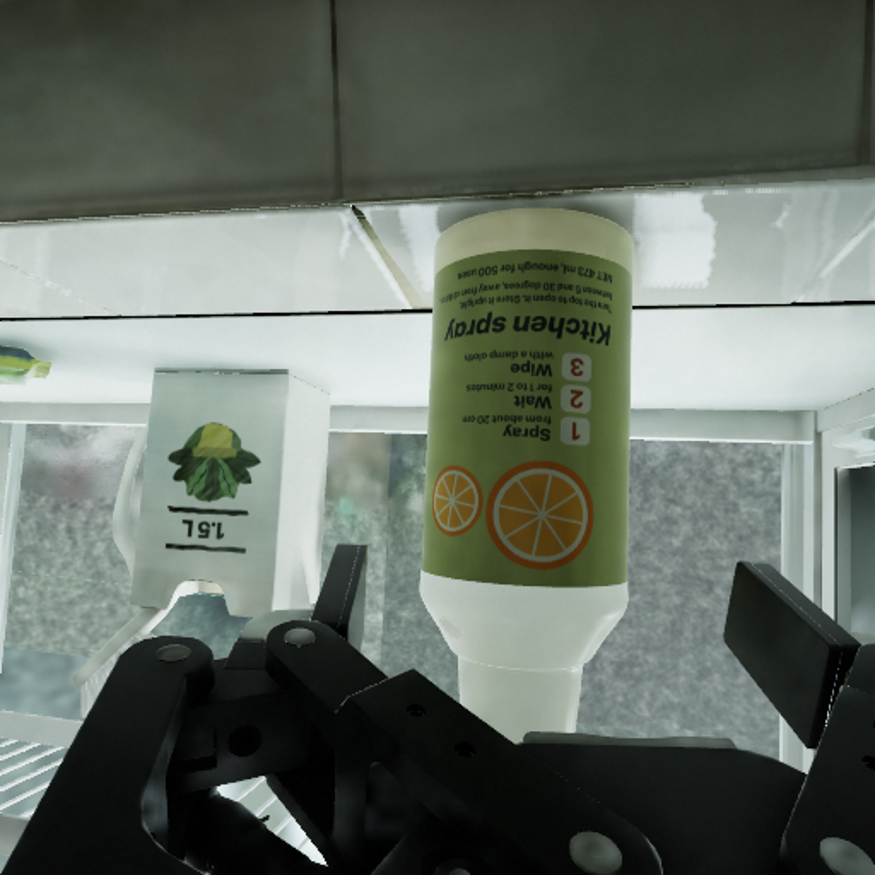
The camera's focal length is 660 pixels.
- Does the direction the gripper faces take it within 2.7 cm of the point at (559, 378)?
- No.
- For the fingers to point straight at the green packet, how much horizontal and vertical travel is needed (centimeters)? Roughly is fine. Tell me briefly.
- Just 29 cm left and 1 cm up.
- Please estimate how far the white jug at (226, 463) lies ahead of the gripper tips along its pointing axis. Measure in centimeters. Roughly is fine. Tell me briefly.
- 31 cm ahead.
- What is the lateral distance, with direction, from the gripper tips to the white jug at (226, 463) (centimeters)? Roughly is fine. Tell me briefly.
- Roughly 17 cm left for the white jug at (226, 463).
- Sideways move to line up with the point at (199, 530), please. Measure in centimeters. Roughly is fine. Tell me briefly.
- 19 cm left, roughly.
